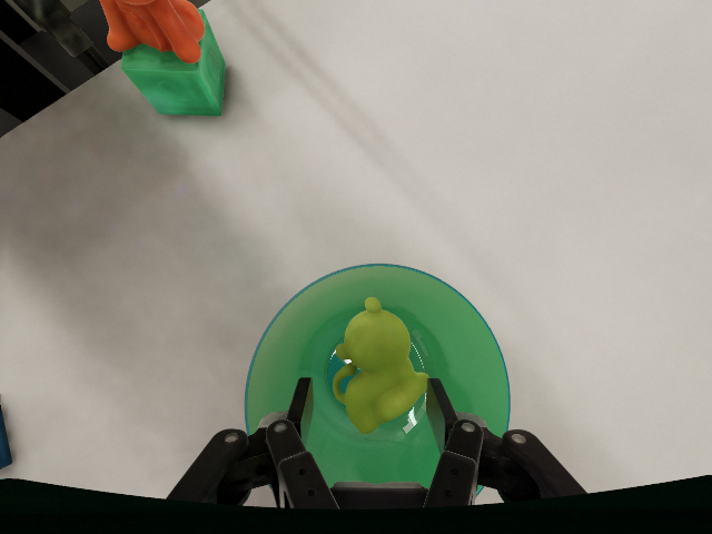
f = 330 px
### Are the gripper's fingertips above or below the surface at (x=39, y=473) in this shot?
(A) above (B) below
(A)

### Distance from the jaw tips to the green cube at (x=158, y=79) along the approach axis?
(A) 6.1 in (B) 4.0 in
(B)

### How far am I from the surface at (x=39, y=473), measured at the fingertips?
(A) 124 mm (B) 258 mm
(B)

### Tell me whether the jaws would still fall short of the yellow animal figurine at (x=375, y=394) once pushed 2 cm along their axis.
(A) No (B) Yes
(B)

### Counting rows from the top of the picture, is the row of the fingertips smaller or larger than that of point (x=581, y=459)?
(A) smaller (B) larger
(A)

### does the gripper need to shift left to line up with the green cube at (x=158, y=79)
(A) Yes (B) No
(A)

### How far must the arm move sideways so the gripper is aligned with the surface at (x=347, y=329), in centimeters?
left: 1.4 cm

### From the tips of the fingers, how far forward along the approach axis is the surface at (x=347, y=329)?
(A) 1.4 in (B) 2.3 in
(B)

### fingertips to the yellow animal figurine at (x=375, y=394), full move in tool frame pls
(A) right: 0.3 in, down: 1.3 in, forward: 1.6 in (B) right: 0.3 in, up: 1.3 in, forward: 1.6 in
(A)

